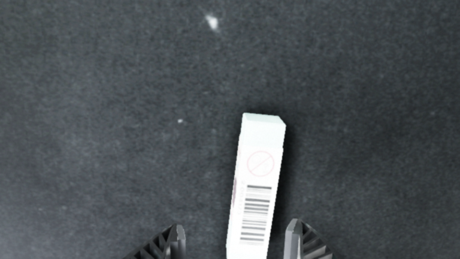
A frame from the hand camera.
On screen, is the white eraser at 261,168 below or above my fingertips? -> above
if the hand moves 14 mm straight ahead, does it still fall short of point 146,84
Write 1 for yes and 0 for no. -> 1
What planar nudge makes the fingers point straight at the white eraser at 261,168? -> right by 10 mm and up by 17 mm
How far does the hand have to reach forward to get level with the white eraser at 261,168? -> 17 mm
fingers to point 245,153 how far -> 29 mm
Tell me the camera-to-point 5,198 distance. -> 143 mm
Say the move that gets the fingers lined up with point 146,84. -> left by 33 mm and up by 45 mm
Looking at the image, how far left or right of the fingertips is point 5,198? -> left by 92 mm
